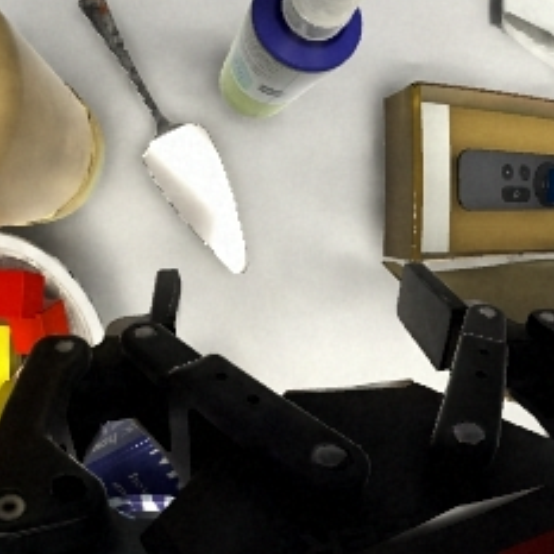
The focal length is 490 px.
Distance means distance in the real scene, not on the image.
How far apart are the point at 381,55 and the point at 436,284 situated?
25.3cm

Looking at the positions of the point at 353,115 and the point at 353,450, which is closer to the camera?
the point at 353,450

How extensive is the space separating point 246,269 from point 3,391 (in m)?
0.183

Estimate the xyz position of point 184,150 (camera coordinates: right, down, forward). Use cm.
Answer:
(-5.9, -8.1, 30.2)

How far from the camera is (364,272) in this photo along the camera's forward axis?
358mm

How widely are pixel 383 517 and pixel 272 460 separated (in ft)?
0.067

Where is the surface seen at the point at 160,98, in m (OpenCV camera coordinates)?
(-0.078, -0.121, 0.307)

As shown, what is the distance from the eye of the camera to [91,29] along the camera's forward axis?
288mm

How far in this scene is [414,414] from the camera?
94 mm

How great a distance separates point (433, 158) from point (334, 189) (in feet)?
0.266

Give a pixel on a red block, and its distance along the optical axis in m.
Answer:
(24, 298), 0.256 m

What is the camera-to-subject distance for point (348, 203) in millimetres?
347

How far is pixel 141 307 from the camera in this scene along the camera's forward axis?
1.072 ft

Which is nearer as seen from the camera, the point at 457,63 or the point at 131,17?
the point at 131,17

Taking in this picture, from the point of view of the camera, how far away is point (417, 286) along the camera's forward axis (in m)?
0.157

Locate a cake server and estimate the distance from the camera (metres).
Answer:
[181, 177], 0.305 metres

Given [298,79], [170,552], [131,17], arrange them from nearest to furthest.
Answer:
[170,552] < [298,79] < [131,17]

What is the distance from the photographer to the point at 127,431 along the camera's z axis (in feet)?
1.012

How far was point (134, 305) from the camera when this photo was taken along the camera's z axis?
32.5 cm
